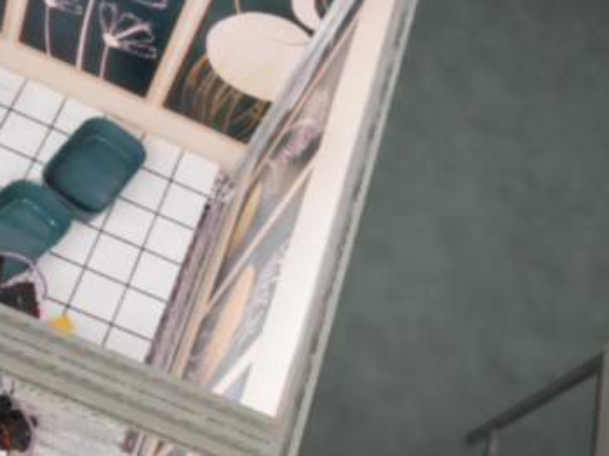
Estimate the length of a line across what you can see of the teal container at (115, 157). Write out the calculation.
True size ≈ 17.0 cm
Opposite edges: (64, 142), (121, 192)
Apparent size = √((121 - 64)² + (192 - 142)²) = 76 px
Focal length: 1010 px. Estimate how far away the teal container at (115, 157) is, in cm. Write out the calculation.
Distance = focal length × true size / apparent size = 1010 × 17.0 / 76 = 225.9 cm
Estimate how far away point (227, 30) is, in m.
2.077
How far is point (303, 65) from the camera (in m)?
2.060
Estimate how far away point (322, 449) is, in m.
3.031
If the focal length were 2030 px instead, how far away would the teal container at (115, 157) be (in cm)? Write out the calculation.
Distance = focal length × true size / apparent size = 2030 × 17.0 / 76 = 454.1 cm
